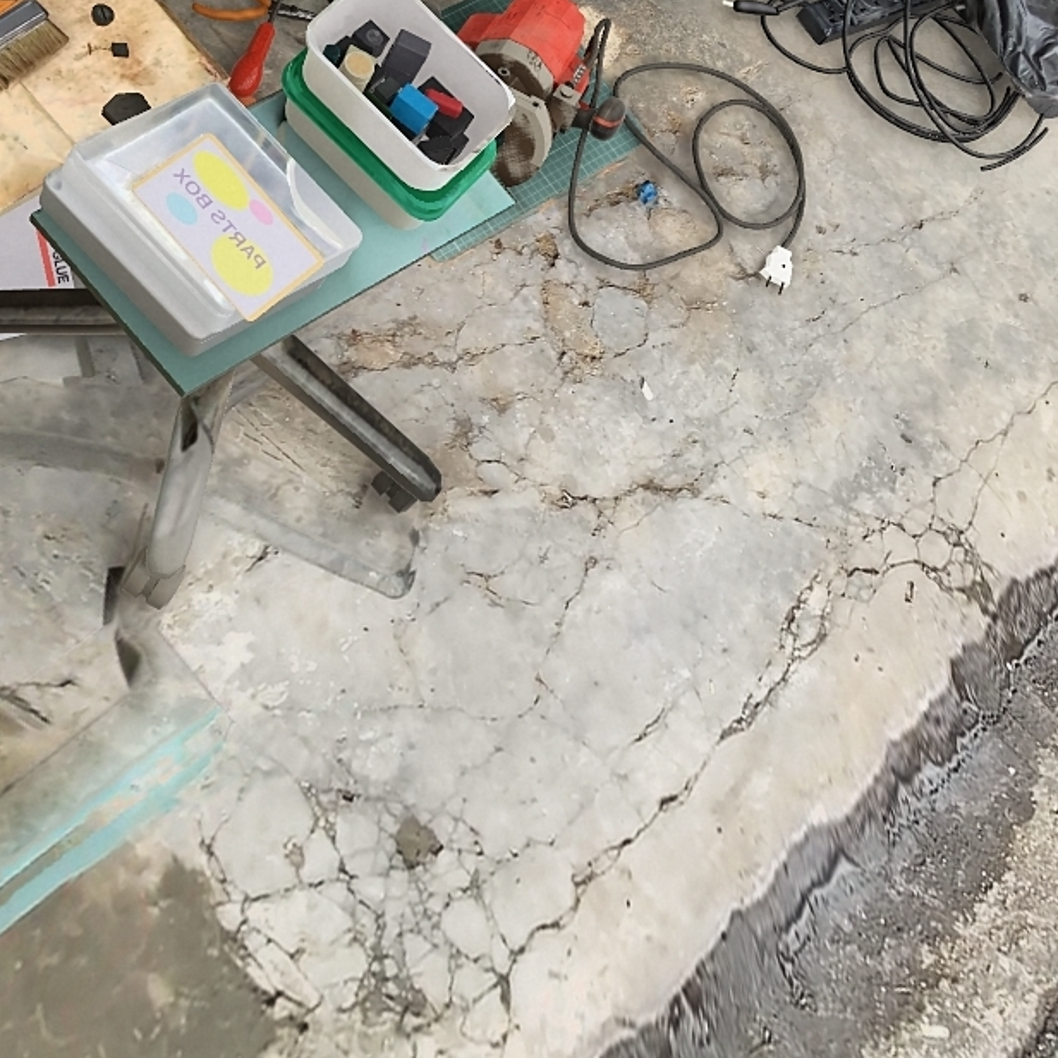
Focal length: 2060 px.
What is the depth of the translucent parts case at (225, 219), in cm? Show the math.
Physical size: about 21.0 cm
Opposite edges: (130, 118), (293, 291)
Size in the image = sqrt((293 - 130)^2 + (291 - 118)^2) = 238 px
Depth = focal length * physical size / size in the image = 2060 * 21.0 / 238 = 181.8 cm
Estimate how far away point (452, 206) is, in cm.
206.1
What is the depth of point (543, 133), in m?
2.434
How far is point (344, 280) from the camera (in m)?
1.971
